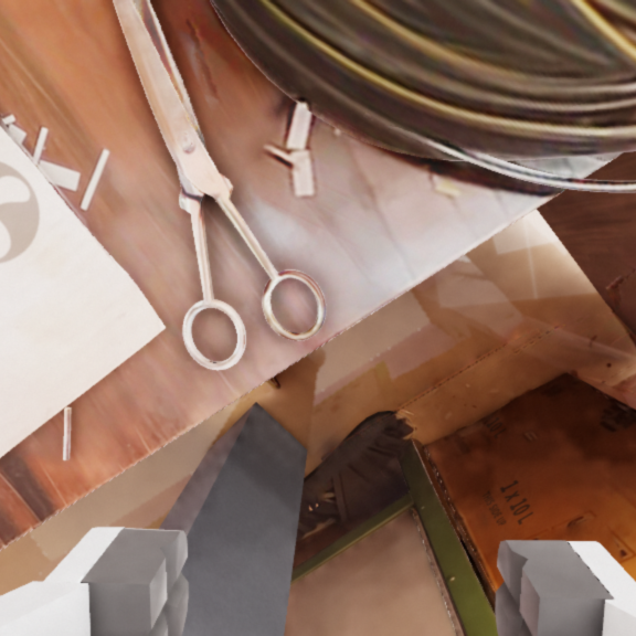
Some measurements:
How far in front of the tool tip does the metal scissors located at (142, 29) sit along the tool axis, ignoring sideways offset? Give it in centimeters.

13.3

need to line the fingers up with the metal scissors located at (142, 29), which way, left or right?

left

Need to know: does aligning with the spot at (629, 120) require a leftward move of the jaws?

nope

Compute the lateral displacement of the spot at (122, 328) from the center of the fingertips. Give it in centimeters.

left 9.2

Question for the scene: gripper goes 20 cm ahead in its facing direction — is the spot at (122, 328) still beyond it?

nope

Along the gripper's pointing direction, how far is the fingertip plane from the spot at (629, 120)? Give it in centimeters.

11.0

